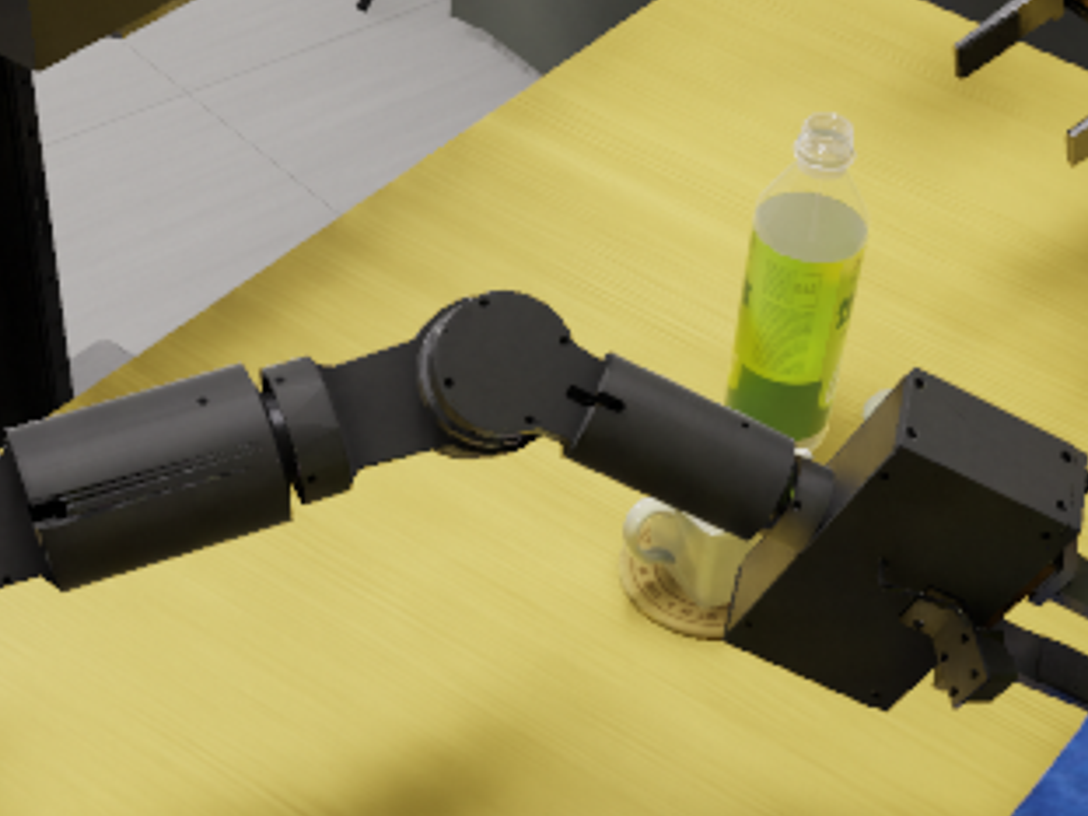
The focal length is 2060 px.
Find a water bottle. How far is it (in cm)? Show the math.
Position in the image: (781, 348)
Edge pixels: (745, 266), (856, 289)
Apparent span = sqrt((856 - 745)**2 + (289 - 266)**2) = 113 px
True span ~ 6.1 cm
Distance from the camera = focal length * true span / apparent span = 2060 * 6.1 / 113 = 111.2 cm
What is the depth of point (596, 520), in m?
1.143
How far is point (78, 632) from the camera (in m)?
1.036
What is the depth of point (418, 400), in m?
0.835
